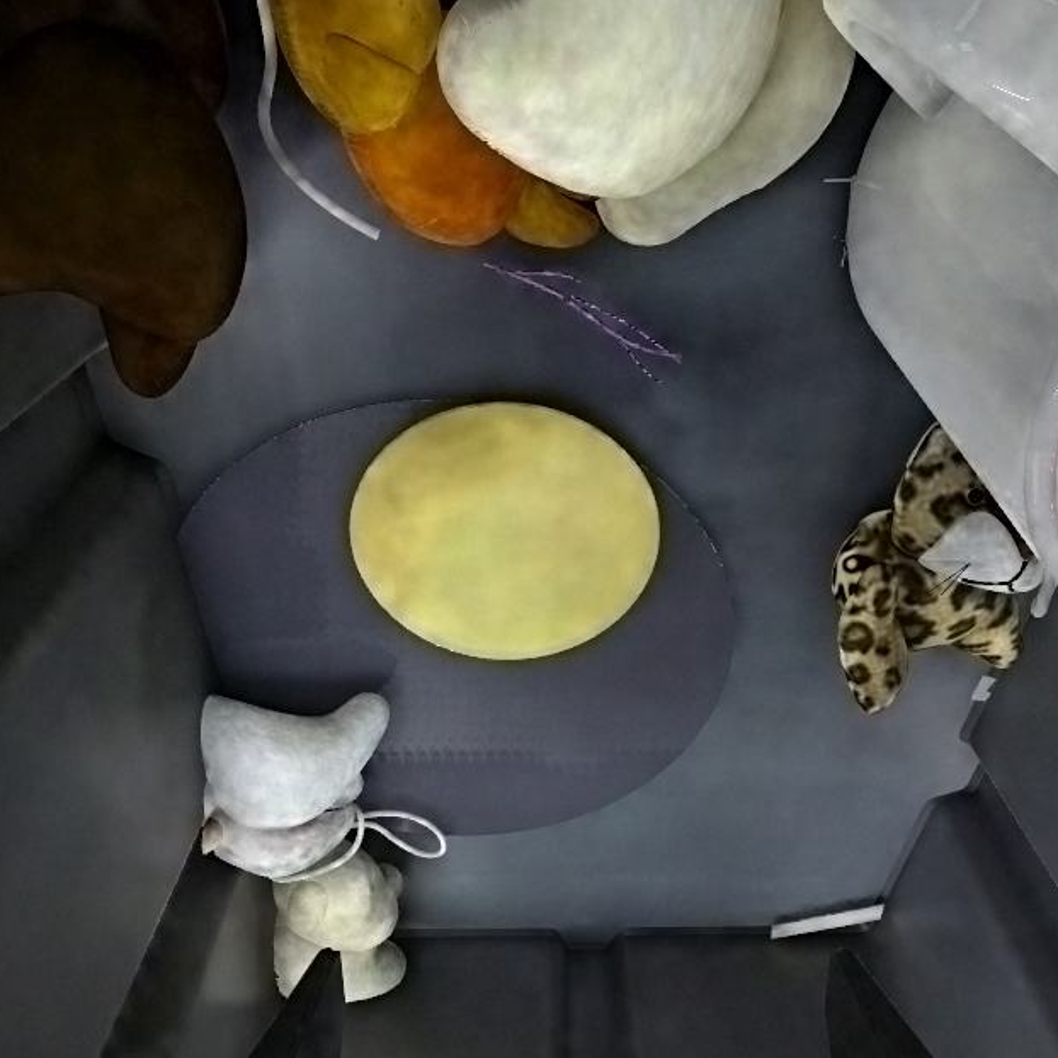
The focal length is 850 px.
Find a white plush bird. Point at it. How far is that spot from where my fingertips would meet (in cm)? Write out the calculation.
Where the fingertips would meet: pixel (585, 980), depth ≈ 13.1 cm
White plush bird: pixel (276, 796), depth ≈ 22.0 cm
Forward = object depth - fingertip depth = 22.0 - 13.1 = 8.9 cm
Right of the fingertips ≈ -7.7 cm
Down from the fingertips ≈ -1.3 cm
Straight-line distance = √(forward² + right² + down²) = √(8.9² + (-7.7)² + (-1.3)²) = 11.8 cm
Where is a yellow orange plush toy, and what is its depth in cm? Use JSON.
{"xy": [330, 26], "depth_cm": 10.7}
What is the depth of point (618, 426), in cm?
18.9
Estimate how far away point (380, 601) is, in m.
0.213
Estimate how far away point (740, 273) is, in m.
0.169
